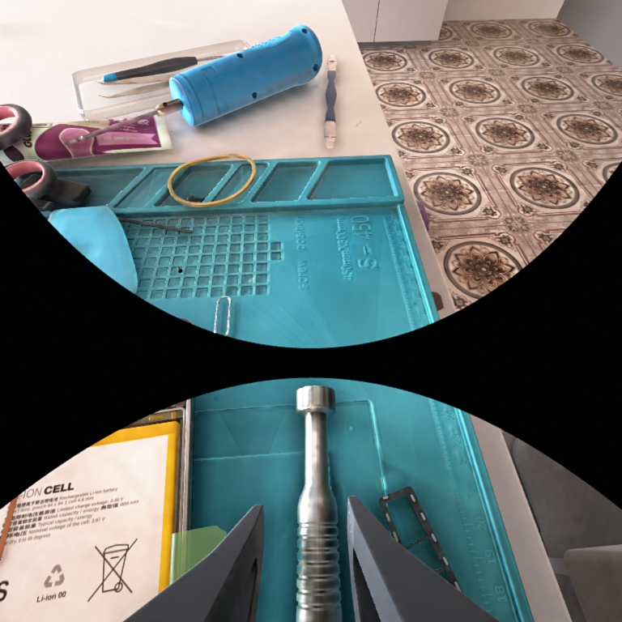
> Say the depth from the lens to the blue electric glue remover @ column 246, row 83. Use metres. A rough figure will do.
Roughly 0.27 m from the viewpoint.
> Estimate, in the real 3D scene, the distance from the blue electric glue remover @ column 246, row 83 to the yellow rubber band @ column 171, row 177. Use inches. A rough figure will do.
Straight line: 4 in.
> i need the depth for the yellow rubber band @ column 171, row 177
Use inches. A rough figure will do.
The camera is 9 in from the yellow rubber band @ column 171, row 177.
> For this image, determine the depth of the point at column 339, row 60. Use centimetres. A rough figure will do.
That's 35 cm.
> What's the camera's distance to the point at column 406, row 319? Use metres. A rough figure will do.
It's 0.18 m away.
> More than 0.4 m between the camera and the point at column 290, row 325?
No.
